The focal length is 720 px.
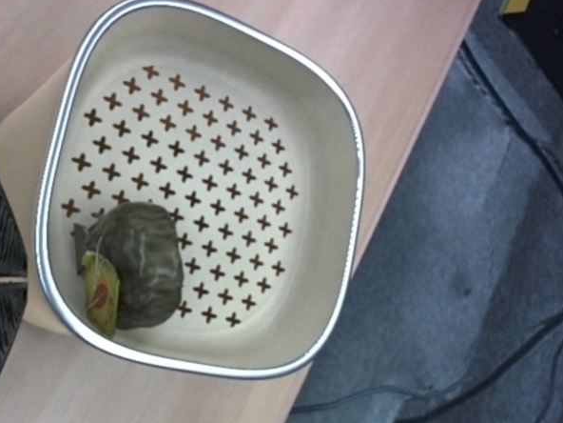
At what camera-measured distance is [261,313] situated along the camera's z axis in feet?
1.082

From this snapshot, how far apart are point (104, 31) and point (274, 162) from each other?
10.5 centimetres

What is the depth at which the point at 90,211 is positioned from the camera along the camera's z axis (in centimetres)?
28.7

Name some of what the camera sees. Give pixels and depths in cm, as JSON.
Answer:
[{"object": "tea bag", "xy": [145, 284], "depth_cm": 25.2}]

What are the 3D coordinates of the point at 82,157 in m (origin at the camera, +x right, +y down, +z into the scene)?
(-0.106, -0.028, 0.390)

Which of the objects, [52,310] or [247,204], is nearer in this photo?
[52,310]

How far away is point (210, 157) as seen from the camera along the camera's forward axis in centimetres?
32.1

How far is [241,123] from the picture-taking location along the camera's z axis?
0.332m

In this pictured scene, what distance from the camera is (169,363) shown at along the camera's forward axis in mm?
270

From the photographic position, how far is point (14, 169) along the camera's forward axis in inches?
11.66

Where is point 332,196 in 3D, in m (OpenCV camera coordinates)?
(0.024, -0.007, 0.344)

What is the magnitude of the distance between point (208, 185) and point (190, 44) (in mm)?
131

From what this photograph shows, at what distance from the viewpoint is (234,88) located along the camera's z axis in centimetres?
33.2

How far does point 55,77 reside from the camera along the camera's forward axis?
11.50 inches

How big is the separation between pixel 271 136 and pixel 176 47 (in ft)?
0.198

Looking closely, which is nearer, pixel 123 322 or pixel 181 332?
pixel 123 322

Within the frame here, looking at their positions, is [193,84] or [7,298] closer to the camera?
[7,298]
